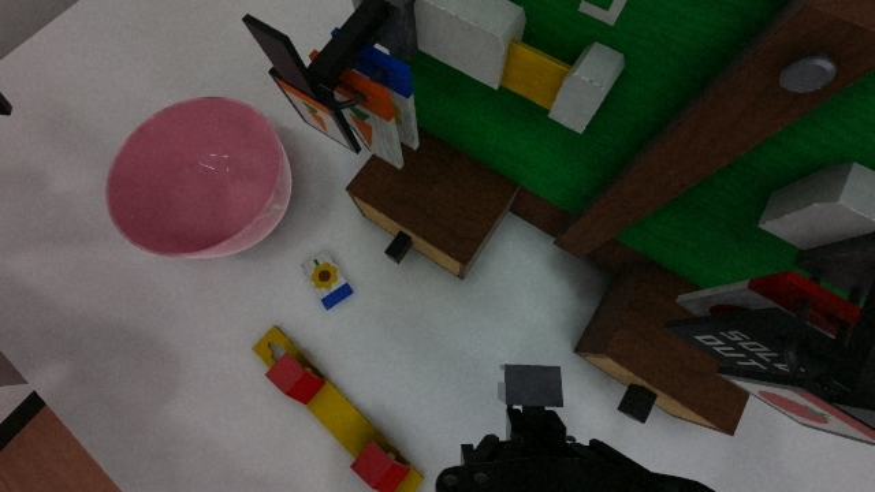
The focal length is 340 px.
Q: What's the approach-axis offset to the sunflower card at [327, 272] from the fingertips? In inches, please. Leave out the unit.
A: 5.8
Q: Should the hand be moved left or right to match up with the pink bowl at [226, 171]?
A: left
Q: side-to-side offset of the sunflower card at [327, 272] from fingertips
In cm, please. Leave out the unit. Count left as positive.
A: +16.3
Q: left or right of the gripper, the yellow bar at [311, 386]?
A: left
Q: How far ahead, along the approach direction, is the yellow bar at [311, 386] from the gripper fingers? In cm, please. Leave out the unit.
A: 11.2
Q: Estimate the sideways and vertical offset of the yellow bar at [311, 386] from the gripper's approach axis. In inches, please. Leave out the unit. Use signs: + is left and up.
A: [+6.4, -0.9]
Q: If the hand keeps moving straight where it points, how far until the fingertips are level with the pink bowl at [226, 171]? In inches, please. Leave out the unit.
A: 6.3
